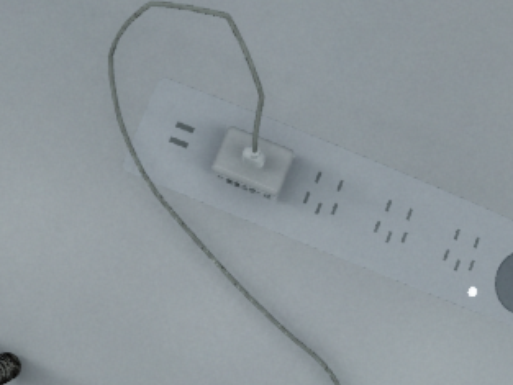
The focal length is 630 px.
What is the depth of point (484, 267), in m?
0.335
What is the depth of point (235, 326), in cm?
33.6
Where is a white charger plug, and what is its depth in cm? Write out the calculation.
Location: (269, 179)
Opposite edges: (218, 149), (285, 176)
Size in pixels = √((285 − 218)² + (176 − 149)²) = 72 px
Physical size ≈ 3.6 cm
Depth = focal length × physical size / size in pixels = 630 × 3.6 / 72 = 31.5 cm
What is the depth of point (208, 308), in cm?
33.8
